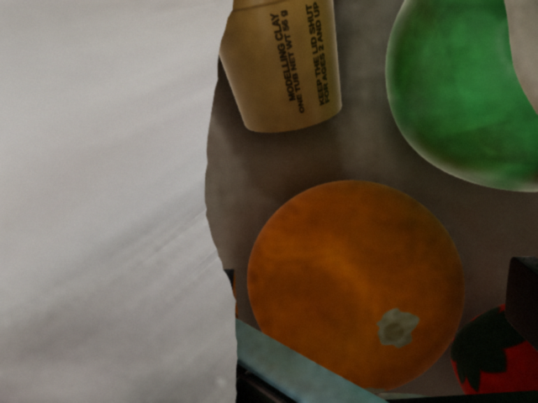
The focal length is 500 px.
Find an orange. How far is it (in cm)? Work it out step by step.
Position in the image: (350, 255)
Endpoints: (264, 225), (456, 331)
Apparent size = √((456 − 264)² + (331 − 225)²) = 219 px
Physical size ≈ 6.9 cm
Depth = focal length × physical size / apparent size = 500 × 6.9 / 219 = 15.8 cm
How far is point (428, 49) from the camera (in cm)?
13.7
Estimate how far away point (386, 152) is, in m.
0.203
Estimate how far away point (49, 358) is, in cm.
7.7
